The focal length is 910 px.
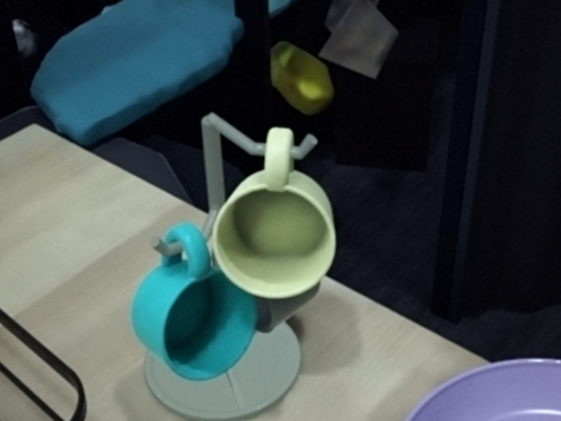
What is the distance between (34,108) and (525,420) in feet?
3.658

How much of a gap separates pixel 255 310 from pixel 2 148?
1.097ft

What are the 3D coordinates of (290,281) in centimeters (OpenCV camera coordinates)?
(0.5, 3.8, 48.0)

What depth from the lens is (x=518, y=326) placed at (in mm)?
1747

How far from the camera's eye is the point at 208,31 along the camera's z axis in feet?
4.994

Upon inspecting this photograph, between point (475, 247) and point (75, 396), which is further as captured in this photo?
point (475, 247)

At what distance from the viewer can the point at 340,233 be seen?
6.524 ft

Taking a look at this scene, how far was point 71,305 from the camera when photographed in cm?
59.9

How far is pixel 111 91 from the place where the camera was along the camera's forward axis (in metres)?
1.366

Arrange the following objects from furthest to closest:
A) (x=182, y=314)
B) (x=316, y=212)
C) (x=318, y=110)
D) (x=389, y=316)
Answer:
(x=318, y=110) > (x=389, y=316) > (x=182, y=314) > (x=316, y=212)

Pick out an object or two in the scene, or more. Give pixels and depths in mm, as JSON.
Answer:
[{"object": "teal cup", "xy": [196, 306], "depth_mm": 534}, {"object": "pale yellow-green mug", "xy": [270, 211], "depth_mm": 497}]

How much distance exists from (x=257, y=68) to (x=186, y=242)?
117.4cm

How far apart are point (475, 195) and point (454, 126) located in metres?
0.136

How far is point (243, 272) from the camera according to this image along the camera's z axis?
0.479m

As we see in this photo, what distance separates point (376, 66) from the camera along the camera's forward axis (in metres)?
1.629

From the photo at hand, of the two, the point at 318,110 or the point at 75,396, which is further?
the point at 318,110

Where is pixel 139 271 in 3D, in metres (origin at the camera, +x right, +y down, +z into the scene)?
(-0.096, 0.042, 0.624)

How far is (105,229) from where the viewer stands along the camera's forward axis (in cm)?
66.1
